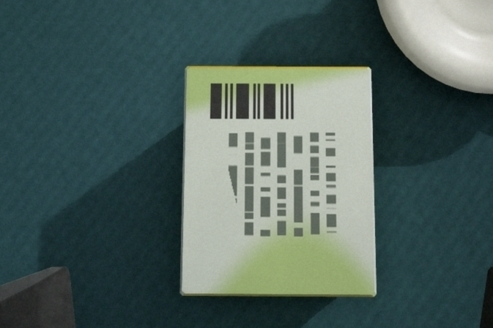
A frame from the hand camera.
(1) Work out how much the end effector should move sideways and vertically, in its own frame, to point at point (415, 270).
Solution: right 1.7 in, down 1.4 in
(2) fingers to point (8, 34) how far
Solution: 5.1 in
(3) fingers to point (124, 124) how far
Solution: 3.8 in
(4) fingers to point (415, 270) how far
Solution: 3.4 in
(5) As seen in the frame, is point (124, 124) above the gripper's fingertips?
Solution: yes
